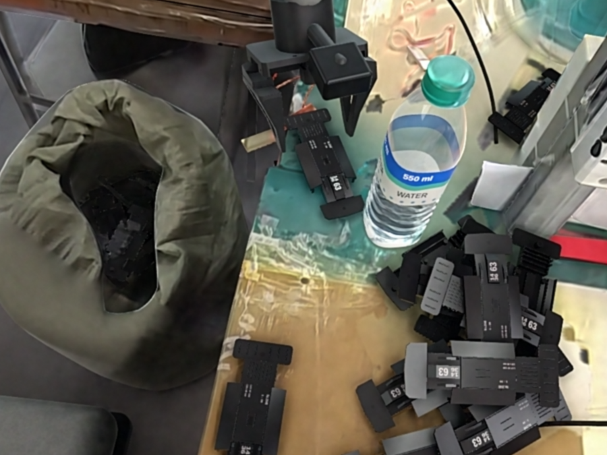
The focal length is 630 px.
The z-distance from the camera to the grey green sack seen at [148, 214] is 1076 millimeters.
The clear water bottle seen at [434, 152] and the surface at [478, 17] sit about 388 millimeters from each other.
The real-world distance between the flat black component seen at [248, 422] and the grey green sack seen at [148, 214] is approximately 630 millimeters.
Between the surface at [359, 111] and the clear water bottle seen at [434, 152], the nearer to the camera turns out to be the clear water bottle seen at [434, 152].
